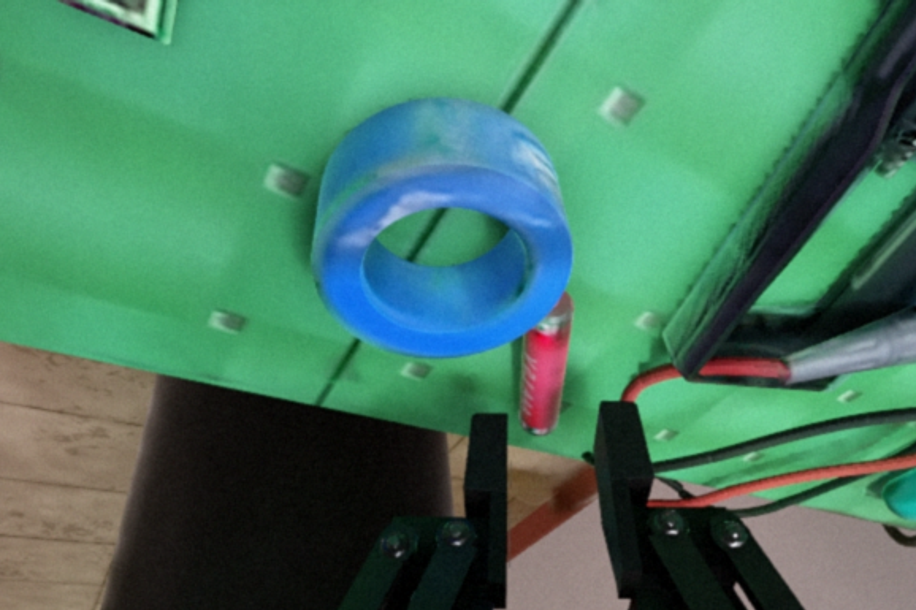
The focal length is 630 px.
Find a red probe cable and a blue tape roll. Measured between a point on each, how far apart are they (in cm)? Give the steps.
Red probe cable: at (821, 472), depth ≈ 19.9 cm
Blue tape roll: at (501, 300), depth ≈ 10.8 cm
Difference in the image plane ≈ 10.8 cm
Depth difference = 19.9 - 10.8 = 9.1 cm
Straight-line distance = √(difference in the image plane² + depth difference²) = √(10.8² + 9.1²) = 14.1 cm
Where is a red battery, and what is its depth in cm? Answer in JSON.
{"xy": [539, 346], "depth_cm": 12.8}
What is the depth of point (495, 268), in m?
0.113
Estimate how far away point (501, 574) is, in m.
0.103
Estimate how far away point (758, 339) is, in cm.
14.9
